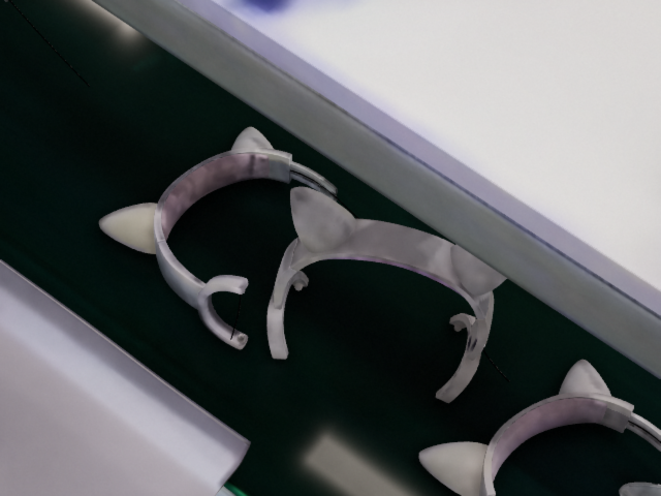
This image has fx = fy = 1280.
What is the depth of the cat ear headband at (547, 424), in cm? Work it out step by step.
True size ≈ 15.9 cm
Endpoints: (419, 459), (629, 403)
Size in the image = sqrt((629 - 419)^2 + (459 - 403)^2) = 217 px
Depth = focal length * true size / size in the image = 1280 * 15.9 / 217 = 93.8 cm
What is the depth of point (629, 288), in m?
0.50
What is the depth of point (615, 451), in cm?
94.4
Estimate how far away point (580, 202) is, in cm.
51.0
